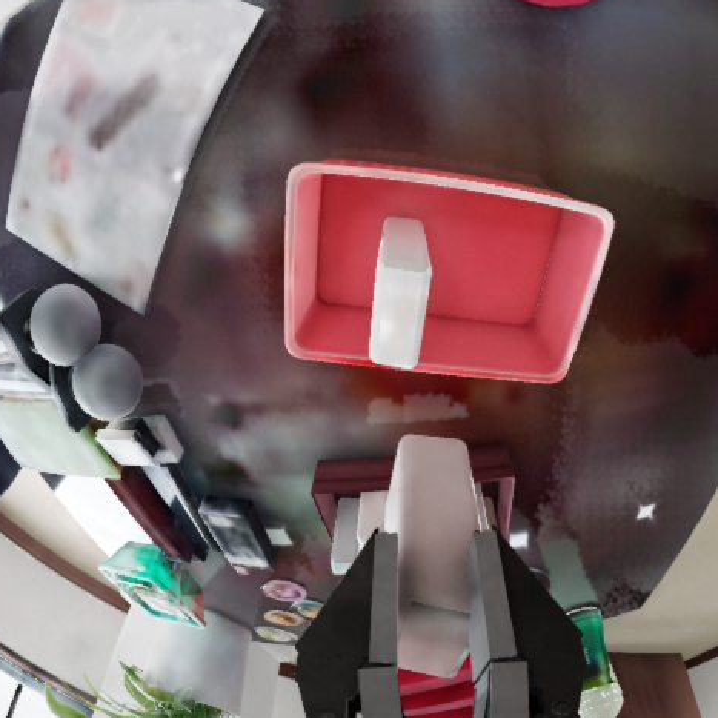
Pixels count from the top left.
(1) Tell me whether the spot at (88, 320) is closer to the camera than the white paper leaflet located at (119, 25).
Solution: no
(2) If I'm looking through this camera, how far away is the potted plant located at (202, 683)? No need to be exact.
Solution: Somewhere near 0.44 metres.
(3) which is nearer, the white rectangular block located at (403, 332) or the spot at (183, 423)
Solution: The white rectangular block located at (403, 332) is the nearer one.
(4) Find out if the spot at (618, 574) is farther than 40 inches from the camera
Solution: no
